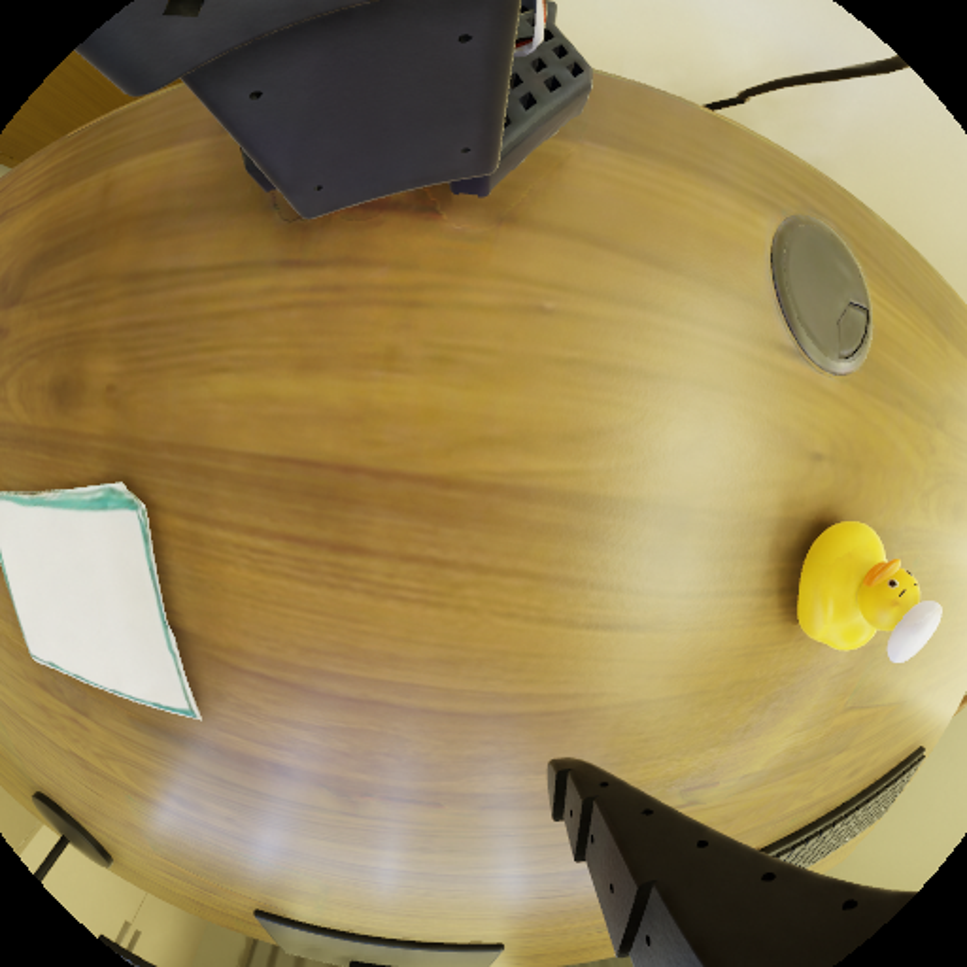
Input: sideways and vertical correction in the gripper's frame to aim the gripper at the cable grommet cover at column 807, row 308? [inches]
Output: The alignment correction needed for the cable grommet cover at column 807, row 308 in the tool frame is 5.0 inches to the right and 5.0 inches up.
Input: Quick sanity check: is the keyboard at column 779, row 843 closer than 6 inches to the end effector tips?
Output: no
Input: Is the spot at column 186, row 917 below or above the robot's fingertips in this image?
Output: In the image, the spot at column 186, row 917 is below the robot's fingertips.
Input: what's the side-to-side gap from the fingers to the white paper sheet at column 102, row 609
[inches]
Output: 6.5 inches to the left or so.
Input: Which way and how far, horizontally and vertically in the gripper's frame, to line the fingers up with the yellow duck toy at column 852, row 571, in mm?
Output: The gripper should go 143 millimeters to the right and 24 millimeters up.
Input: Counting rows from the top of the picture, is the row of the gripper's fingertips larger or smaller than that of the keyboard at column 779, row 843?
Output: The row number is smaller for the gripper's fingertips.
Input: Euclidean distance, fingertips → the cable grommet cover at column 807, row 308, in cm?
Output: It measures 18.3 centimeters.
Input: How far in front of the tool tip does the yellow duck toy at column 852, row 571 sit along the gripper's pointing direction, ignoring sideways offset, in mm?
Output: Around 45 millimeters forward.
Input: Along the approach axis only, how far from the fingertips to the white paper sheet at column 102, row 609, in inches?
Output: 2.2 inches along the approach axis.
